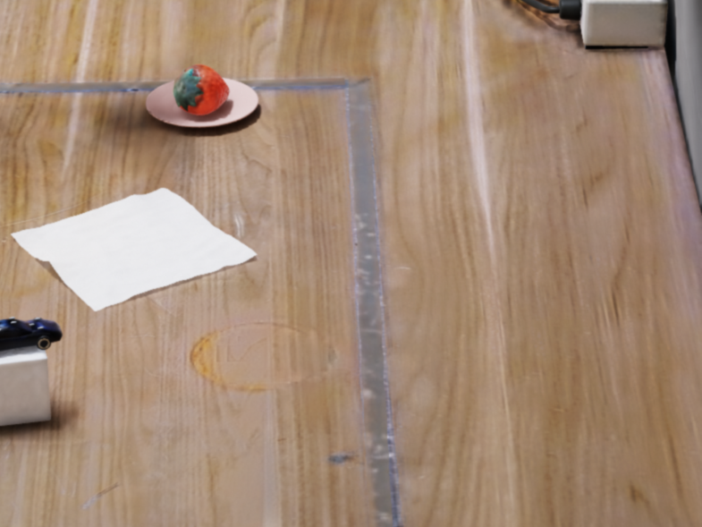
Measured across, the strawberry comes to 0.04 m.
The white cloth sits 2.64 m from the camera.
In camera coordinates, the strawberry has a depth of 2.82 m.
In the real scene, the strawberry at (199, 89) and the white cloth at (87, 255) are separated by 0.25 m, point to point.
